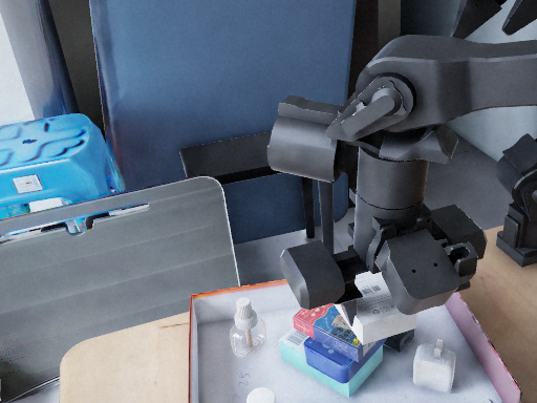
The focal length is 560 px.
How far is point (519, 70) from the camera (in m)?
0.369
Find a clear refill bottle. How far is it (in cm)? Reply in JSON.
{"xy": [253, 342], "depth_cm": 68.2}
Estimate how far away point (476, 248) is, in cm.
51.5
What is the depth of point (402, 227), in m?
0.470
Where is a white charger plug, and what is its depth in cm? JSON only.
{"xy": [438, 377], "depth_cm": 61.0}
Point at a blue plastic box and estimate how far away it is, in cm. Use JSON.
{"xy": [327, 362], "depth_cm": 60.4}
